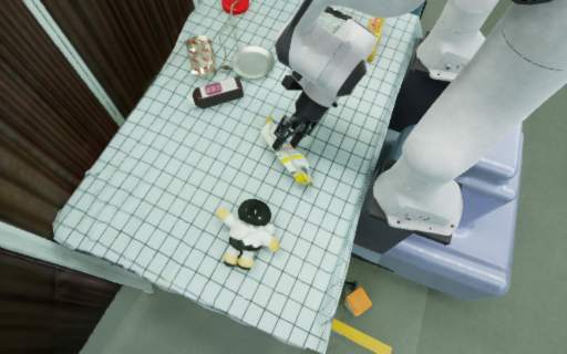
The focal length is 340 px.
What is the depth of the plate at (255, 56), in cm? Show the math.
Real span ~ 13.2 cm
Edges: (231, 62), (274, 62)
Span in the image = 274 - 231 = 43 px
Depth = focal length * real span / span in the image = 340 * 13.2 / 43 = 104.4 cm
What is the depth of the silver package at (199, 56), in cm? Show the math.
Real span ~ 7.8 cm
Edges: (189, 59), (214, 54)
Span in the image = sqrt((214 - 189)**2 + (59 - 54)**2) = 25 px
Depth = focal length * real span / span in the image = 340 * 7.8 / 25 = 106.1 cm
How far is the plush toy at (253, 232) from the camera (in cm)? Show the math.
Real span ~ 11.1 cm
Edges: (229, 239), (274, 227)
Span in the image = sqrt((274 - 229)**2 + (239 - 227)**2) = 47 px
Depth = focal length * real span / span in the image = 340 * 11.1 / 47 = 80.3 cm
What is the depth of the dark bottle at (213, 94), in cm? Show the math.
Real span ~ 14.3 cm
Edges: (193, 100), (242, 86)
Span in the image = sqrt((242 - 193)**2 + (100 - 86)**2) = 51 px
Depth = focal length * real span / span in the image = 340 * 14.3 / 51 = 95.3 cm
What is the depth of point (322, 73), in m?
0.64
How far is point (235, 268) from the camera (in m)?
0.82
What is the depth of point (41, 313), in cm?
89.0
